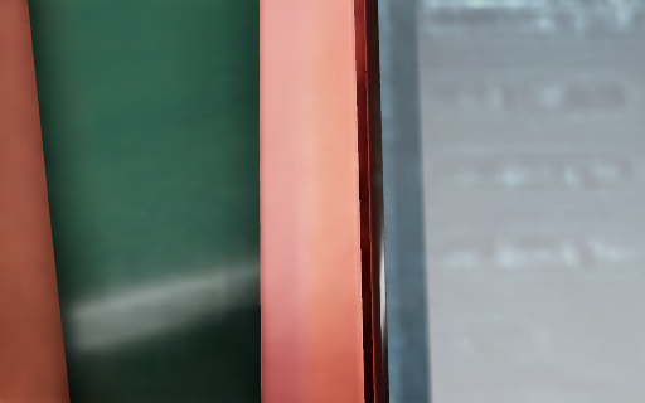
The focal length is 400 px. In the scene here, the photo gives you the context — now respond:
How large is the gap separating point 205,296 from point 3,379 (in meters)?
0.047

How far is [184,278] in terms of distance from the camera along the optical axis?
11.4 centimetres

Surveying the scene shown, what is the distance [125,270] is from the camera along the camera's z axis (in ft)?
0.374

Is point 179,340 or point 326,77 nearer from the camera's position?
point 326,77

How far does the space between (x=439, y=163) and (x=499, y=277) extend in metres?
0.027

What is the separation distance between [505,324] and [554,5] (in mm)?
71

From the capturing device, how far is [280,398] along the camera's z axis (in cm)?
7.2

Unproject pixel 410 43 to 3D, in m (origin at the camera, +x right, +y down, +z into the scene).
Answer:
(0.019, -0.035, 0.088)

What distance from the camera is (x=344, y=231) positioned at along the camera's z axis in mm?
76

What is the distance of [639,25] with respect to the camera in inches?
3.52

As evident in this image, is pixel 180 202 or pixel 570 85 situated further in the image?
pixel 180 202

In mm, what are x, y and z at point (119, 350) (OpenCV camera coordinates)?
(-57, 42, 112)

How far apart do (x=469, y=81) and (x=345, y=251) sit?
0.047m

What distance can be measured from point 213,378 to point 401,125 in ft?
0.278

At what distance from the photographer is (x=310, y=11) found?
0.080 meters

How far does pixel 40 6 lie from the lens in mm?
122

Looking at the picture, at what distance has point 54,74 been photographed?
0.120 meters

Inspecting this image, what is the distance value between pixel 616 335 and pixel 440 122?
0.187ft

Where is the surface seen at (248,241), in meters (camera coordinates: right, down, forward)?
(-0.021, 0.011, 0.115)

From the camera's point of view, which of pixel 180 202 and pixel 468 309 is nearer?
pixel 468 309

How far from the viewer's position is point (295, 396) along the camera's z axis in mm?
72
